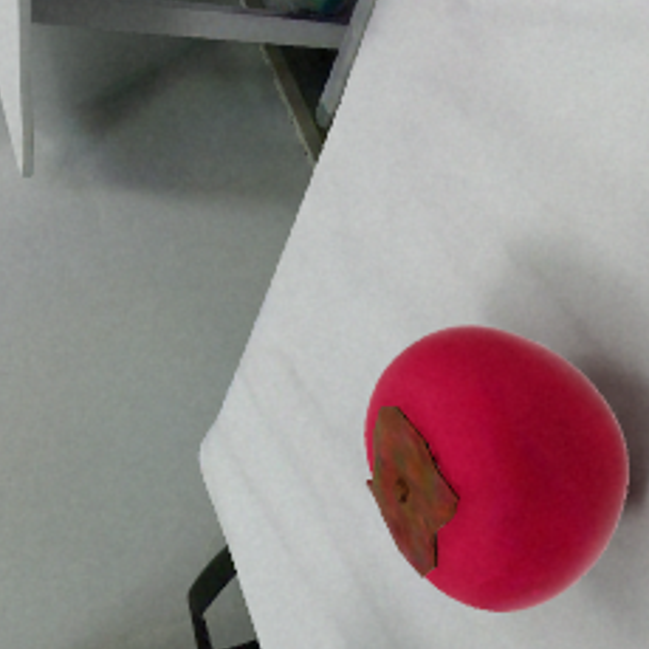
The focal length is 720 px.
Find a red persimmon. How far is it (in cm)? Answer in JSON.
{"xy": [483, 481], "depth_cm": 17.9}
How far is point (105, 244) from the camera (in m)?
1.51
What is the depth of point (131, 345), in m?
1.42
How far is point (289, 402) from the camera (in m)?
0.44
